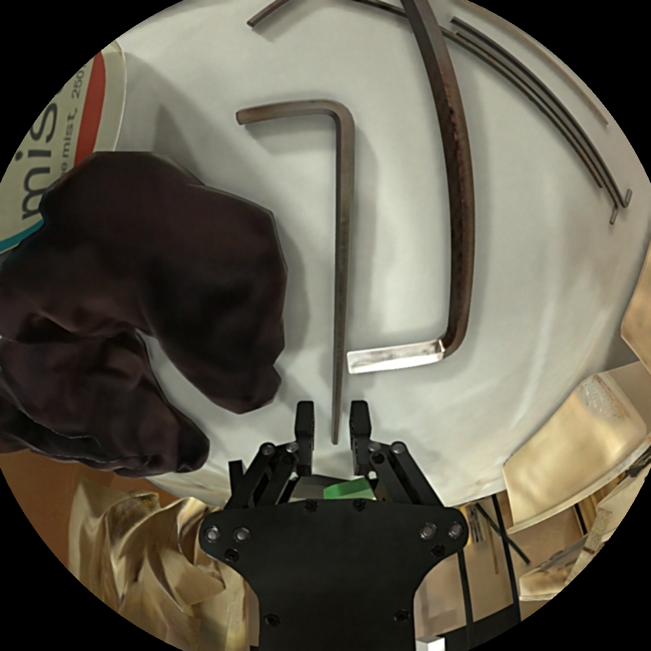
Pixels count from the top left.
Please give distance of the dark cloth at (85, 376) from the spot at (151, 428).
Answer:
Just about 5.2 centimeters.
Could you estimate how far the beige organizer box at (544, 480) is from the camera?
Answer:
I'd estimate 12.6 centimeters.
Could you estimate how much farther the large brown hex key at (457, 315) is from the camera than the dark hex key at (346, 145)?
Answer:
It's 2.6 centimeters farther away.
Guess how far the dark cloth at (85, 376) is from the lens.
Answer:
The dark cloth at (85, 376) sits about 7.1 centimeters away.
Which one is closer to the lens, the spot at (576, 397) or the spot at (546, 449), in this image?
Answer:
The spot at (576, 397), I think.
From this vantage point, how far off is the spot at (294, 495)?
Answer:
Depth: 17.9 centimeters.
